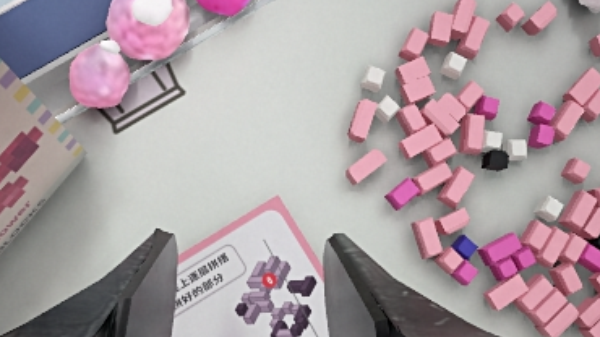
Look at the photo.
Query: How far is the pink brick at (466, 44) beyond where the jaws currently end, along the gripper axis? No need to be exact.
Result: Around 0.12 m.
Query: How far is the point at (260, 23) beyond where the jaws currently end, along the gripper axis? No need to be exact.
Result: Around 0.13 m.
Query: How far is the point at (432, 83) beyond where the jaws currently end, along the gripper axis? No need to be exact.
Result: Around 0.11 m.
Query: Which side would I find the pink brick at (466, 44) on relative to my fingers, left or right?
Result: Right.
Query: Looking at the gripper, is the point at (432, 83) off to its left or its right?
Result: Right.
